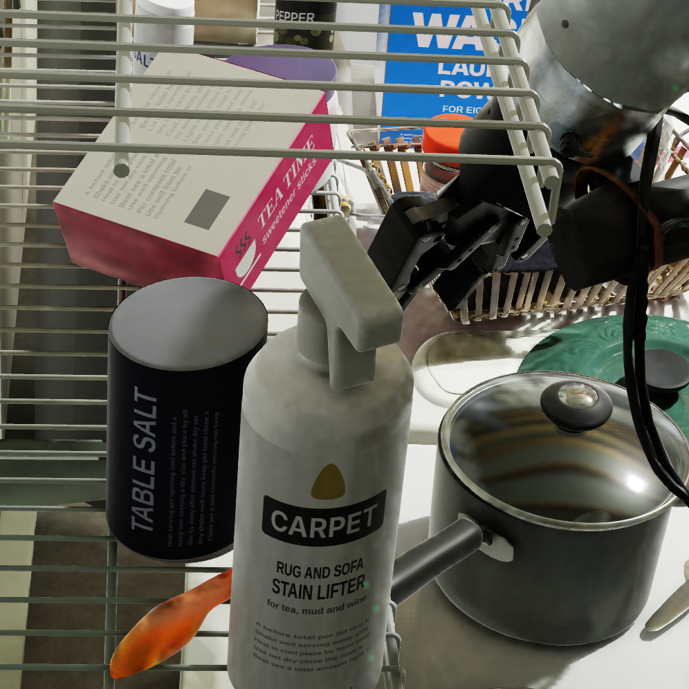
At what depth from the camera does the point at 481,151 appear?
1.108 metres

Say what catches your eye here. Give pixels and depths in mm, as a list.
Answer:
- glass lid (529, 464): 1495 mm
- white spray container (296, 461): 937 mm
- orange utensil (148, 649): 1052 mm

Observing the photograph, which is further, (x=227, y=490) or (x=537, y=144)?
(x=227, y=490)

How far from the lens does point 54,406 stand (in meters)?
3.044

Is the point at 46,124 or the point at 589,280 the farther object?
the point at 46,124

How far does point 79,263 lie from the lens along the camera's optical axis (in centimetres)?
135.7

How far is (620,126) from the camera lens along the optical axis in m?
1.060

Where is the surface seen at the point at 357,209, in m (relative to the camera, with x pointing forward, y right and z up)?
(2.040, 0.013, 0.134)

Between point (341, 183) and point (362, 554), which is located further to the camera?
point (341, 183)

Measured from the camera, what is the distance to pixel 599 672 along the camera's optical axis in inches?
59.98

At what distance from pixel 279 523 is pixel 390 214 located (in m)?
0.230

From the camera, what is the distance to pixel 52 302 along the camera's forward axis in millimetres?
2951

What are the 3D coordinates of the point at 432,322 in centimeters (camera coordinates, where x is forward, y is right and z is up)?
(188.6, 8.1, 2.0)

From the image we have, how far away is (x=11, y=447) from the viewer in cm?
121.8

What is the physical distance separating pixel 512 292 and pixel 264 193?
0.588 m

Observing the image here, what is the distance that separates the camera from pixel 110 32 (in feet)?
8.655

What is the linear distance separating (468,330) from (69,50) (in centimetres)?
101.7

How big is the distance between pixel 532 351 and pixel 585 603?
0.366 meters
